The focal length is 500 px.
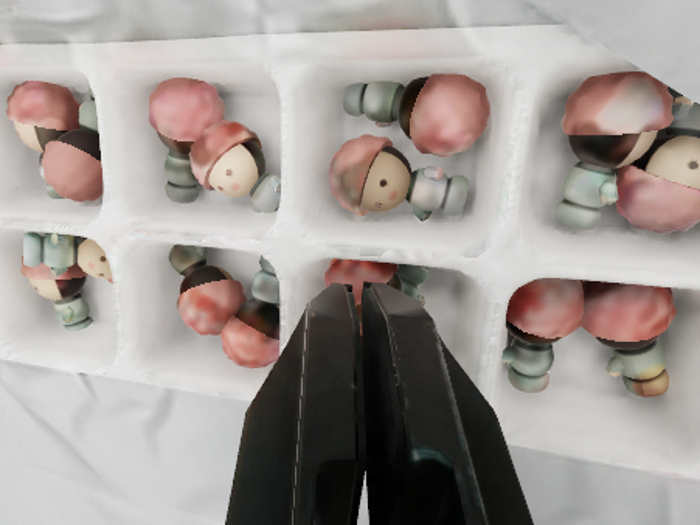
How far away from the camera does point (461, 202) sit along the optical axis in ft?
0.388

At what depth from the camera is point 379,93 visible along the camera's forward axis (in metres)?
0.115

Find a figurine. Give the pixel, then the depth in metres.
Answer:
[623,126], 0.101 metres

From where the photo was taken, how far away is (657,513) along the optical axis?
0.108 meters

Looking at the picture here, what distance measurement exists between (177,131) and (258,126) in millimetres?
22

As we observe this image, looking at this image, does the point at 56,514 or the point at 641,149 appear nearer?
the point at 641,149

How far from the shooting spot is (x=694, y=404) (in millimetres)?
111

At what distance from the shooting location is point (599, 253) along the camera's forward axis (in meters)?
0.106

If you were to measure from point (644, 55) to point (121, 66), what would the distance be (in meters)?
0.103

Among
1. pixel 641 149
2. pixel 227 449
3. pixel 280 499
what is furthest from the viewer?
pixel 227 449

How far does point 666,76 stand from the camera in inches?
3.49

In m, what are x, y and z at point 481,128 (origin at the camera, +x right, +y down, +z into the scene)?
(0.028, -0.029, 0.111)

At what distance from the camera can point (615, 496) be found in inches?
4.27

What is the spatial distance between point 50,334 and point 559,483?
0.147 m

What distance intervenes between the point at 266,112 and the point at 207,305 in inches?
2.11

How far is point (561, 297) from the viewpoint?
112 mm

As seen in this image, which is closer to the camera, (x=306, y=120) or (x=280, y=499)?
(x=280, y=499)

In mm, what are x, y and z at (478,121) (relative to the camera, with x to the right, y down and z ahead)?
(27, -30, 109)
